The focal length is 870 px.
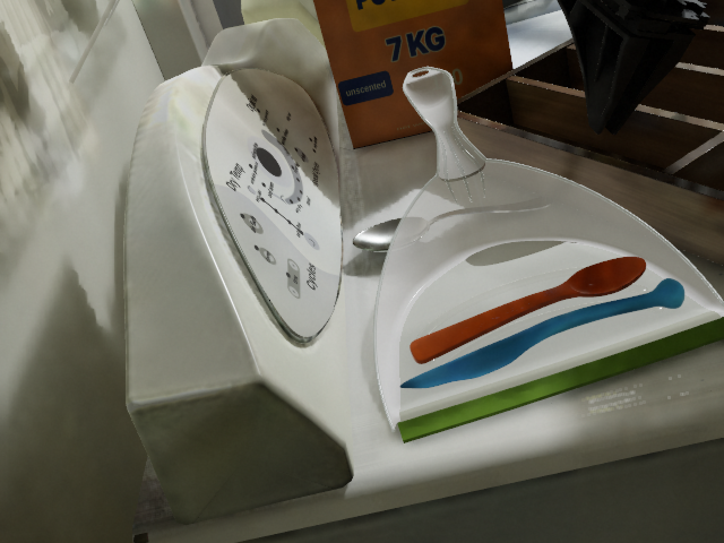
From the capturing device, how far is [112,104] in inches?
56.01

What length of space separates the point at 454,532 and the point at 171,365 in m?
0.183

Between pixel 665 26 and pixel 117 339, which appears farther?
pixel 117 339

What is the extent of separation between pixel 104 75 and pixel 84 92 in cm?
13.9

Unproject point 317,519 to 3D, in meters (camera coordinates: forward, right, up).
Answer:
(0.475, -0.024, -0.136)

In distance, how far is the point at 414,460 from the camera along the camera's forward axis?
18.64 inches

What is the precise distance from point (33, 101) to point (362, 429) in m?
0.780

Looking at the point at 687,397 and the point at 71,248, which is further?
the point at 71,248

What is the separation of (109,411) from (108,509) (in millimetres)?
129

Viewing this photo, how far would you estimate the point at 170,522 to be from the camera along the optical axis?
0.486 metres

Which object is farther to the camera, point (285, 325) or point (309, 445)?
point (285, 325)

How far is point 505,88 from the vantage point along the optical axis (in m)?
0.761

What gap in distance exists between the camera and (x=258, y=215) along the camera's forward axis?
1.812 feet

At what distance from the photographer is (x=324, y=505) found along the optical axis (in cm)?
47.3

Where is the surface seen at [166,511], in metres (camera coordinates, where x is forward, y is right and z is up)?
(0.492, -0.111, -0.136)

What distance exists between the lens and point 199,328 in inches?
18.02

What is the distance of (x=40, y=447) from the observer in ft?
2.804
